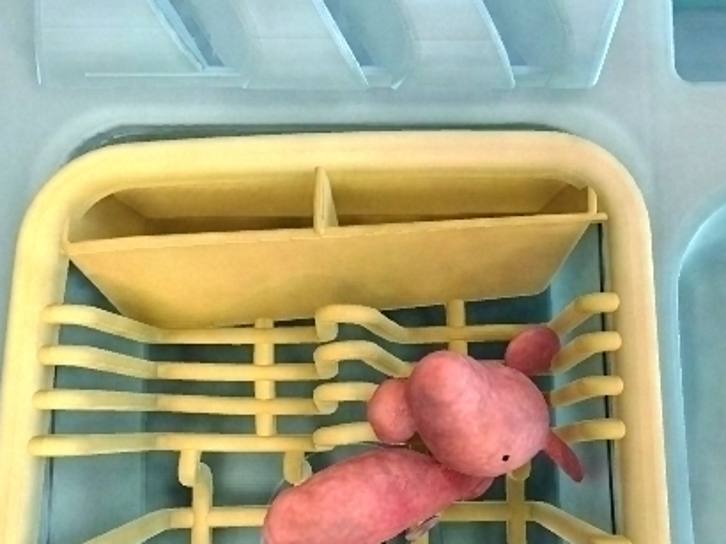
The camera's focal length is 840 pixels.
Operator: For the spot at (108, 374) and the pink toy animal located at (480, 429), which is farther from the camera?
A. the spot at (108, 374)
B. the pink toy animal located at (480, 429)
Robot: A. the spot at (108, 374)
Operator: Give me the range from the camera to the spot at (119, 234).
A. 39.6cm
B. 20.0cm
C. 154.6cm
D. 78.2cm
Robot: B. 20.0cm
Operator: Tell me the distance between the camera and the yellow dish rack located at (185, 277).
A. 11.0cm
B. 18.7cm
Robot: B. 18.7cm
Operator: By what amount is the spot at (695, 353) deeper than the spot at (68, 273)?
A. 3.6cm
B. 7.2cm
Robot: A. 3.6cm
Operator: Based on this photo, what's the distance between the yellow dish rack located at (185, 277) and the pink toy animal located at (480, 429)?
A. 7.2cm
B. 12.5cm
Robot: A. 7.2cm
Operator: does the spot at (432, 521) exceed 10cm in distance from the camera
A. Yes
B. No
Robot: A. Yes
